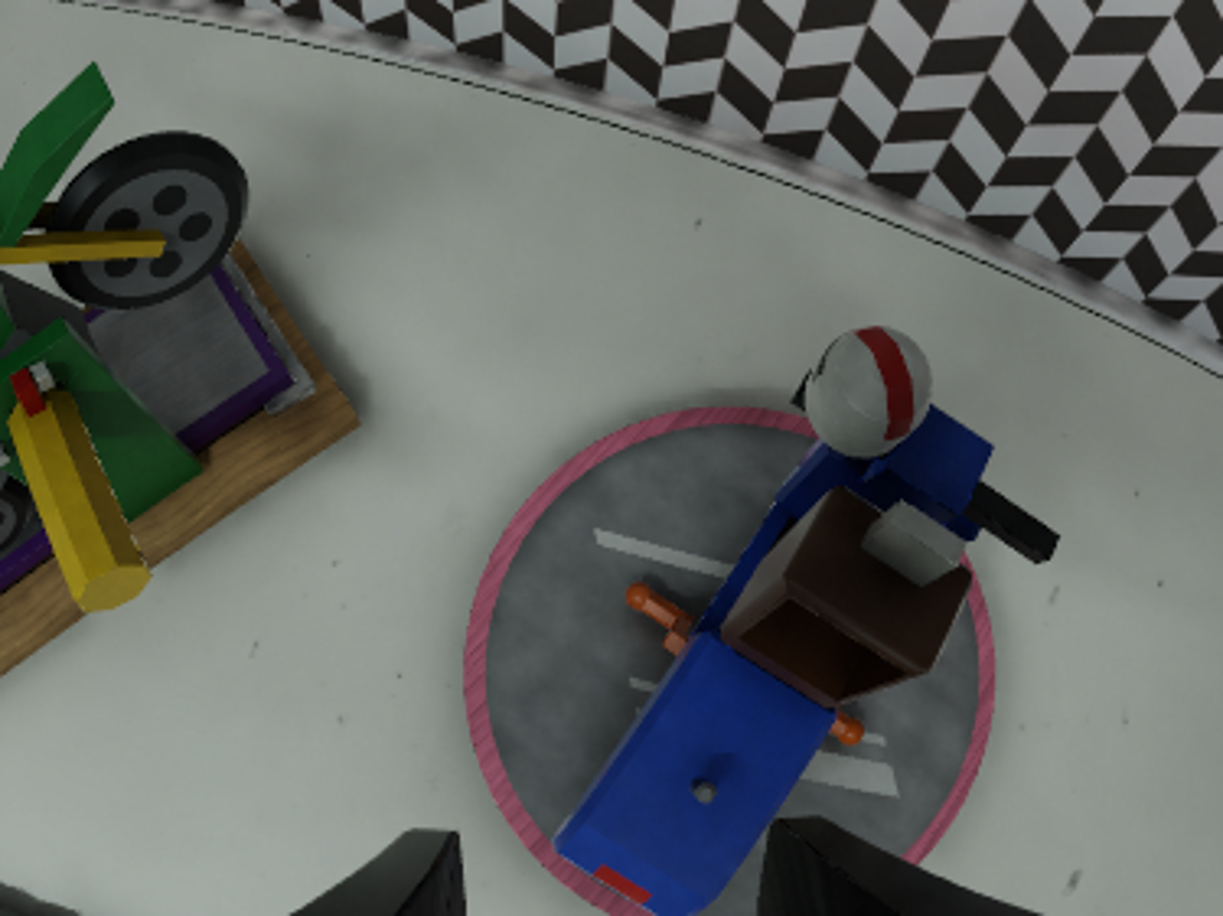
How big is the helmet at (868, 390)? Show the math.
Physical span: about 2.0 cm
Endpoints: (826, 349), (911, 433)
Apparent span = sqrt((911 - 826)^2 + (433 - 349)^2) = 120 px
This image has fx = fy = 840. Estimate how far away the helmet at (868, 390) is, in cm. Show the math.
Depth = focal length * physical span / apparent span = 840 * 2.0 / 120 = 14.0 cm
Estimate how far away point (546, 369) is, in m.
0.288
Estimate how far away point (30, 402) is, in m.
0.168
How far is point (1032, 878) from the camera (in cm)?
22.1
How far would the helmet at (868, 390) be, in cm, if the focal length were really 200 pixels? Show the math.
Depth = focal length * physical span / apparent span = 200 * 2.0 / 120 = 3.3 cm
